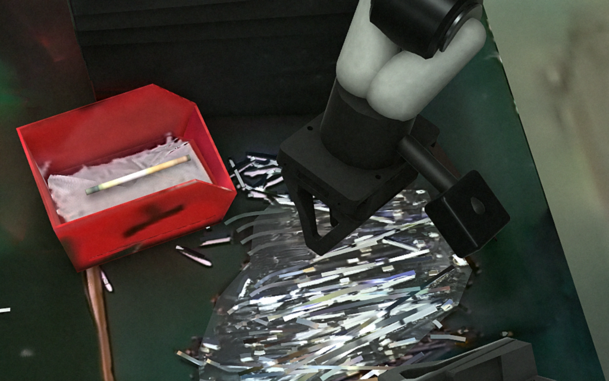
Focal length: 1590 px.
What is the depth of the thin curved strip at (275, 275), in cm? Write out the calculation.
True size ~ 4.8 cm
Edge pixels: (254, 285), (312, 259)
Apparent size = sqrt((312 - 254)**2 + (285 - 259)**2) = 64 px
Depth = focal length * true size / apparent size = 1590 * 4.8 / 64 = 119.2 cm
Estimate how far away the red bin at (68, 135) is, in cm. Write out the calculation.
True size ~ 14.0 cm
Edge pixels: (42, 201), (214, 142)
Apparent size = sqrt((214 - 42)**2 + (201 - 142)**2) = 182 px
Depth = focal length * true size / apparent size = 1590 * 14.0 / 182 = 122.3 cm
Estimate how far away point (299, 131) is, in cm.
103.8
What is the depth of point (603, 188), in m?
2.14
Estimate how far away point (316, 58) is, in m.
1.23
